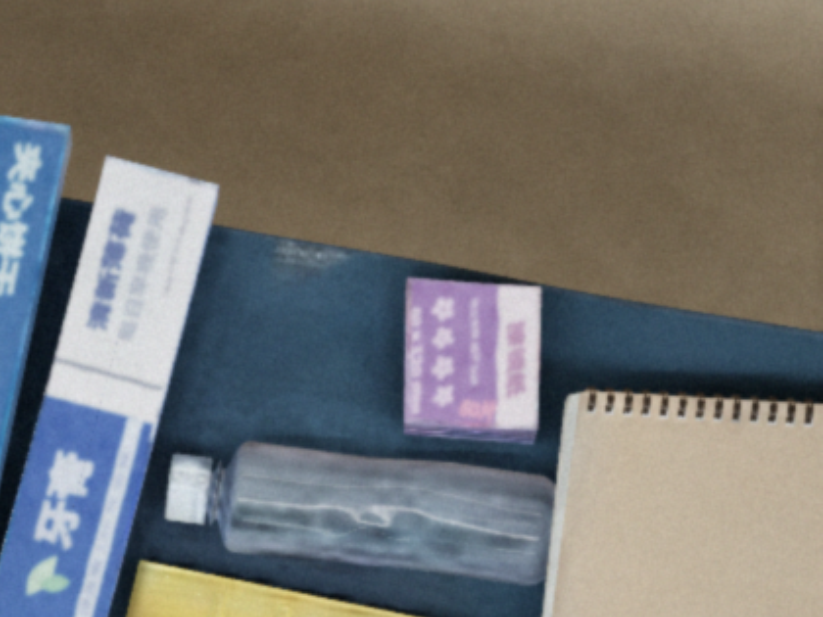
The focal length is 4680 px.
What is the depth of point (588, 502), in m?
2.234
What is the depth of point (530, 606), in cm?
228.8
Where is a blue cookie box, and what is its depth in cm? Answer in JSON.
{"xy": [8, 167], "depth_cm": 225.3}
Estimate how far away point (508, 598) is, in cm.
228.8
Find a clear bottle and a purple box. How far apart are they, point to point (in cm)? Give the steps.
Clear bottle: pixel (492, 523), depth ≈ 223.4 cm
Purple box: pixel (455, 365), depth ≈ 225.1 cm
Difference across the image ≈ 7.8 cm
Depth difference = 225.1 − 223.4 = 1.7 cm
Distance = √(difference across the image² + depth difference²) = √(7.8² + 1.7²) = 8.0 cm
